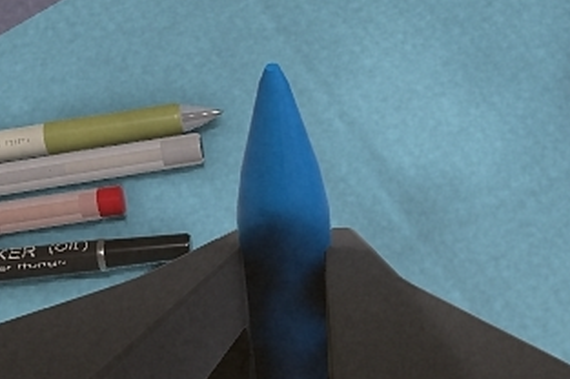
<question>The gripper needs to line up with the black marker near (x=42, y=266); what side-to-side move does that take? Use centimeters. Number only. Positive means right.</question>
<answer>-9.4</answer>
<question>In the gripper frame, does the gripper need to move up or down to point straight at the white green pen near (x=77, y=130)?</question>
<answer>down</answer>
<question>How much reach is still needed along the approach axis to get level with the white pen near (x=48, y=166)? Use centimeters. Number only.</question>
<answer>17.9</answer>
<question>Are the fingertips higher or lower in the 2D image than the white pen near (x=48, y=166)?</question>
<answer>Lower</answer>
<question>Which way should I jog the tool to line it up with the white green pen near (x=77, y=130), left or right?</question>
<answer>left</answer>
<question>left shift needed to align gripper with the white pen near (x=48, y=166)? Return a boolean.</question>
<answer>True</answer>
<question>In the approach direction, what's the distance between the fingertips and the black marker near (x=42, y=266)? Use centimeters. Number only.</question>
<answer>15.6</answer>
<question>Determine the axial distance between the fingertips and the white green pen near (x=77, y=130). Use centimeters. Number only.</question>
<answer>18.7</answer>
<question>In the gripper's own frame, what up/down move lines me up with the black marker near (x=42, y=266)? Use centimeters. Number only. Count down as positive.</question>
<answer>9.7</answer>
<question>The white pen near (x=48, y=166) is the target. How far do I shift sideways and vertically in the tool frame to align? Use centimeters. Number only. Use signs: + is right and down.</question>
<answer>[-9.6, 7.3]</answer>
